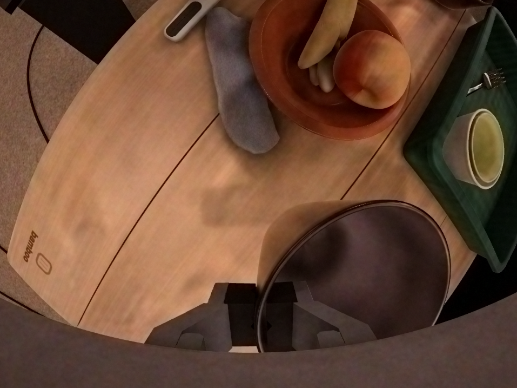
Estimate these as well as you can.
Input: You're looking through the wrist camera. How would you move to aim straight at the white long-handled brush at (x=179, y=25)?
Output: 83 mm left and 191 mm up, roughly.
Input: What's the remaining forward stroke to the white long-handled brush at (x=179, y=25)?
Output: 135 mm or so.
